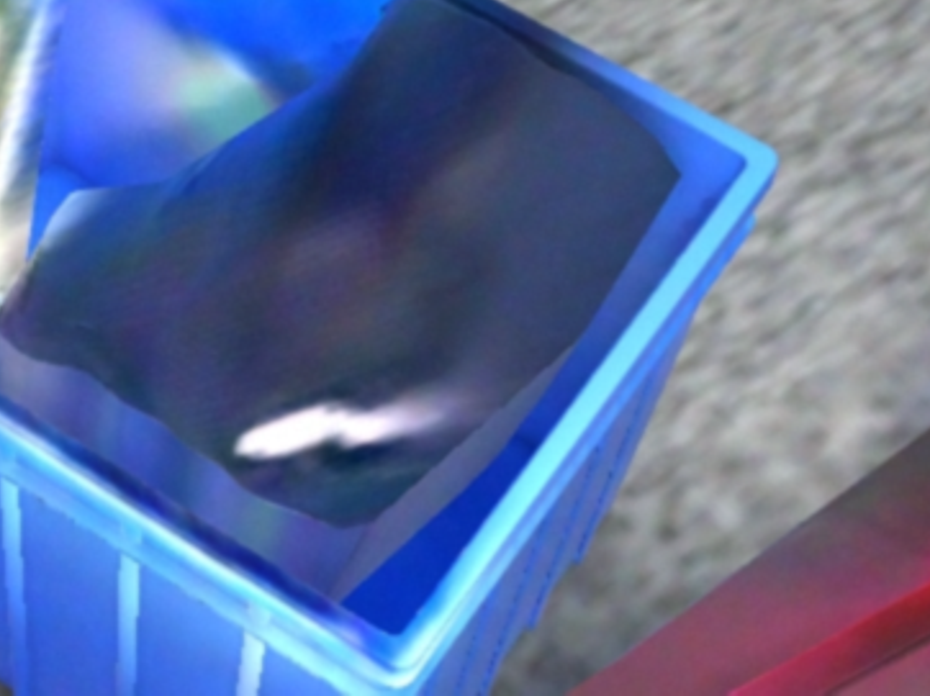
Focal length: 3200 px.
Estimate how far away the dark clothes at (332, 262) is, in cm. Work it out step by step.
True span ≈ 32.7 cm
Opposite edges: (185, 168), (541, 397)
Apparent span = √((541 - 185)² + (397 - 168)²) = 423 px
Distance = focal length · true span / apparent span = 3200 · 32.7 / 423 = 247.4 cm
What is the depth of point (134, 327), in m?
2.380
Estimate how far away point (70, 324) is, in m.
2.389
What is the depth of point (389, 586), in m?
2.846
